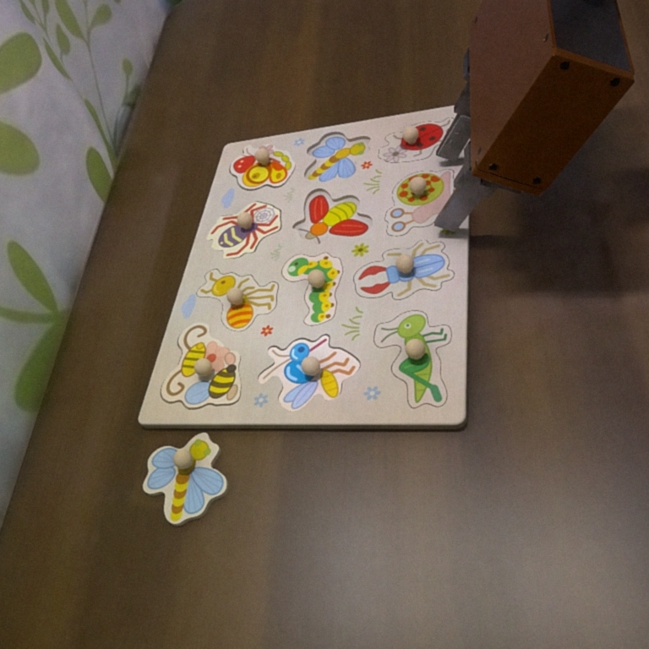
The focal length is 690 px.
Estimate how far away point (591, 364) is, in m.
0.40
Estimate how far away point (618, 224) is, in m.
0.45
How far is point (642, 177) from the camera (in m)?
0.47
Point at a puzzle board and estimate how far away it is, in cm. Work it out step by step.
Pixel: (335, 161)
Edge pixels: (185, 266), (468, 267)
Size in pixels = sqrt((468 - 185)^2 + (267 - 266)^2) = 283 px
Actual size ≈ 22.3 cm
Distance from the camera = focal length * actual size / size in pixels = 690 * 22.3 / 283 = 54.4 cm
